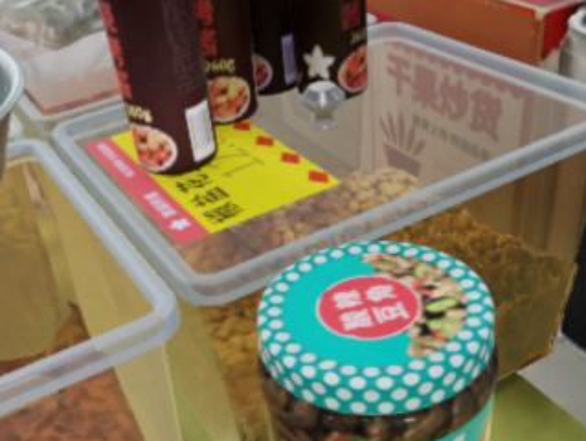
**Question:** Which one is more in the foreground, pixel (373, 302) or pixel (322, 54)?
(1) pixel (322, 54)
(2) pixel (373, 302)
**Answer:** 2

**Question:** Find the depth of pixel (469, 276).
(1) 63.3 centimeters
(2) 14.9 centimeters
(3) 30.7 centimeters
**Answer:** 3

**Question:** I want the one farther from the camera, pixel (285, 68) or pixel (524, 2).
(1) pixel (285, 68)
(2) pixel (524, 2)
**Answer:** 2

**Question:** distance camera pixel (318, 267)
(1) 47.9 centimeters
(2) 32.5 centimeters
(3) 70.7 centimeters
**Answer:** 2

**Question:** In this image, is pixel (349, 26) over 100 centimeters away from the camera?
(1) Yes
(2) No
**Answer:** 2

**Question:** What is the Euclidean distance between pixel (349, 26) and pixel (318, 267)?
(1) 21.2 centimeters
(2) 40.1 centimeters
(3) 143.4 centimeters
(4) 75.8 centimeters
**Answer:** 1

